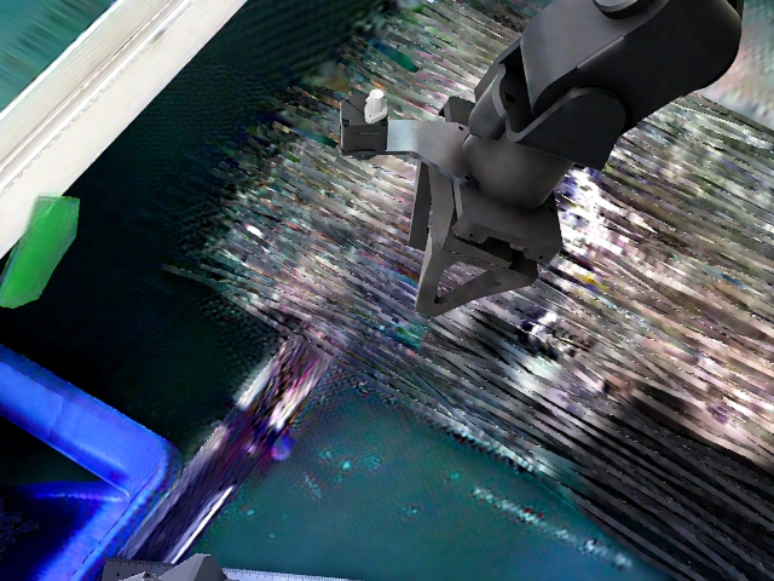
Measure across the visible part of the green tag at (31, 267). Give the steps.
True span ≈ 6.9 cm
Edge pixels: (11, 308), (67, 196)
Span in pixels = √((67 − 11)² + (308 − 196)²) = 125 px
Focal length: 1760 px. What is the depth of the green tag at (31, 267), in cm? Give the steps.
Depth = focal length × true span ÷ span in pixels = 1760 × 6.9 ÷ 125 = 97.2 cm
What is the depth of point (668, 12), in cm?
88.9
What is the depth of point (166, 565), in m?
1.15
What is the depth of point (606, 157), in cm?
94.9
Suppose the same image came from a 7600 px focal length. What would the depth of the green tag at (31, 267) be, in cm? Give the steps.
Depth = focal length × true span ÷ span in pixels = 7600 × 6.9 ÷ 125 = 419.5 cm
